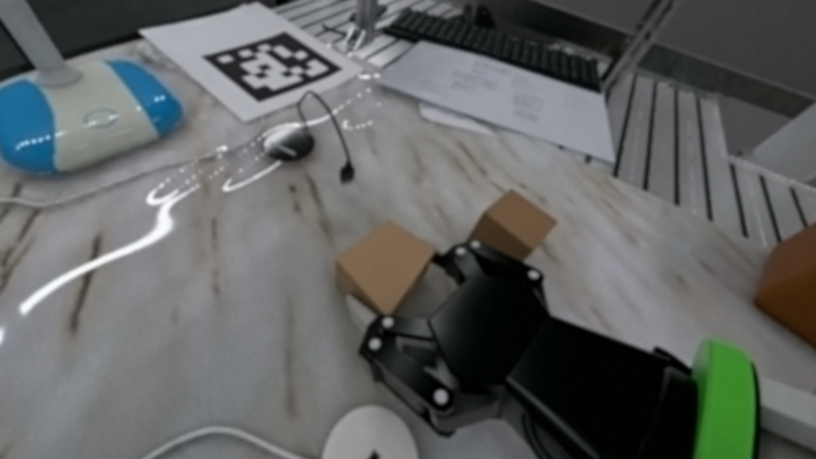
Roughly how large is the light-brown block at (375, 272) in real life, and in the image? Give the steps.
Physical span ≈ 6.7 cm
Edge pixels: (360, 298), (404, 228)
Span in the image = √((404 − 360)² + (298 − 228)²) = 83 px
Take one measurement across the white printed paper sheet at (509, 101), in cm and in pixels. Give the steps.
Physical span ≈ 37.0 cm
Edge pixels: (386, 71), (609, 126)
Span in the image = √((609 − 386)² + (126 − 71)²) = 230 px
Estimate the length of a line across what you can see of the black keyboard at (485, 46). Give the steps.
Physical span ≈ 41.3 cm
Edge pixels: (392, 20), (598, 78)
Span in the image = √((598 − 392)² + (78 − 20)²) = 214 px
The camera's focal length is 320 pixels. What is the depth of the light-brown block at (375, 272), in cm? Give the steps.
Depth = focal length × physical span / span in the image = 320 × 6.7 / 83 = 25.8 cm
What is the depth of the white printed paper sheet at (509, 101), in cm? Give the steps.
Depth = focal length × physical span / span in the image = 320 × 37.0 / 230 = 51.5 cm
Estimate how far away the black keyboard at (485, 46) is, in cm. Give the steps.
Depth = focal length × physical span / span in the image = 320 × 41.3 / 214 = 61.8 cm
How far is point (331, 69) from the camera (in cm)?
52.4
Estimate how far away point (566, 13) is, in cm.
111.8
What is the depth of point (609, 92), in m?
0.615
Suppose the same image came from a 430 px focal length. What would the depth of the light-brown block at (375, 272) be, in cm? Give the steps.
Depth = focal length × physical span / span in the image = 430 × 6.7 / 83 = 34.7 cm
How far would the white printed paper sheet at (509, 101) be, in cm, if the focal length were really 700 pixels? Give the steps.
Depth = focal length × physical span / span in the image = 700 × 37.0 / 230 = 112.6 cm
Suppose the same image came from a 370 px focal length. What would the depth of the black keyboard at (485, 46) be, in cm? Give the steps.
Depth = focal length × physical span / span in the image = 370 × 41.3 / 214 = 71.4 cm
